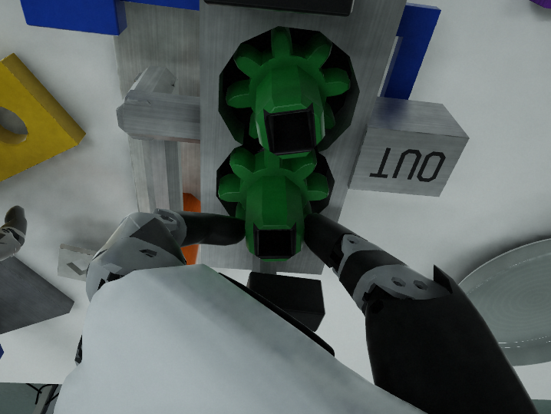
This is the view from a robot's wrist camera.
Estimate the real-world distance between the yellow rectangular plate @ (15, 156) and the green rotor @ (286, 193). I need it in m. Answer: 0.200 meters
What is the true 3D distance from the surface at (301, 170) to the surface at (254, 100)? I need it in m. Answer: 0.033 meters
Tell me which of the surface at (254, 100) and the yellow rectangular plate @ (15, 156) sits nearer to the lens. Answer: the surface at (254, 100)
